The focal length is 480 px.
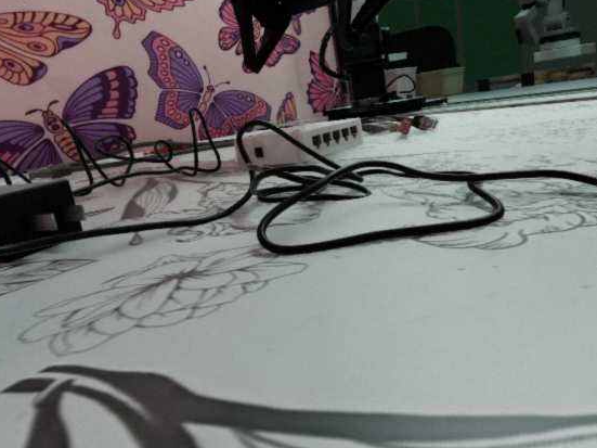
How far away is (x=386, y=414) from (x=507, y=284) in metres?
0.044

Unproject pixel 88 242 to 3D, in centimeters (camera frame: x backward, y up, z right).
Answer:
(-19.6, -0.7, -8.2)

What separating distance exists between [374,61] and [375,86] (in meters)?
0.042

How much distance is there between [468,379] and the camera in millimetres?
65

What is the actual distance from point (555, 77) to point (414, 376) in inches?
50.33

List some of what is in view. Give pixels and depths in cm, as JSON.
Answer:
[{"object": "box", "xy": [446, 87], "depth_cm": 118.9}]

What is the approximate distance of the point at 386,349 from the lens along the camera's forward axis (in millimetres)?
76

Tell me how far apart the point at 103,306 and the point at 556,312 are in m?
0.099

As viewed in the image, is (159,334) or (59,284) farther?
(59,284)

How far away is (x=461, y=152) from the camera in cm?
27.7

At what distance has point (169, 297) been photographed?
117mm

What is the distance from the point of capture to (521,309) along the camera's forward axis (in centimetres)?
8.1

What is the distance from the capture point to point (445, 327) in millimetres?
80

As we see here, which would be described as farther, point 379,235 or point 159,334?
point 379,235

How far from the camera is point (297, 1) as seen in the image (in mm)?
442

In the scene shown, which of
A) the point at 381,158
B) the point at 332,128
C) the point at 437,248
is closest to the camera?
the point at 437,248

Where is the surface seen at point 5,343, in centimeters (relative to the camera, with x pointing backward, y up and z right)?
(-10.7, -2.5, -6.2)

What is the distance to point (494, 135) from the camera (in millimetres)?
334
